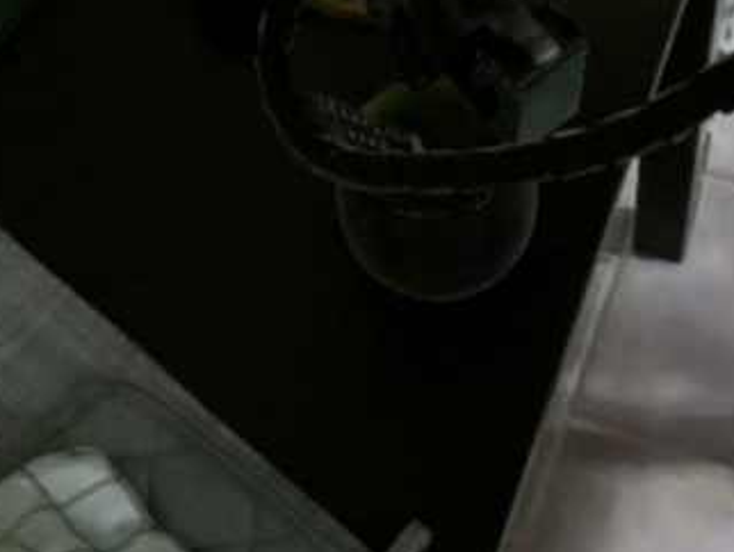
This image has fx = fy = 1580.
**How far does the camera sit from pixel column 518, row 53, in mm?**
486

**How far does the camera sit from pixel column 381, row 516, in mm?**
821

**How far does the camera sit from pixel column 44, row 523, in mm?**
779

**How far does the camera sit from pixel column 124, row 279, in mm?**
900

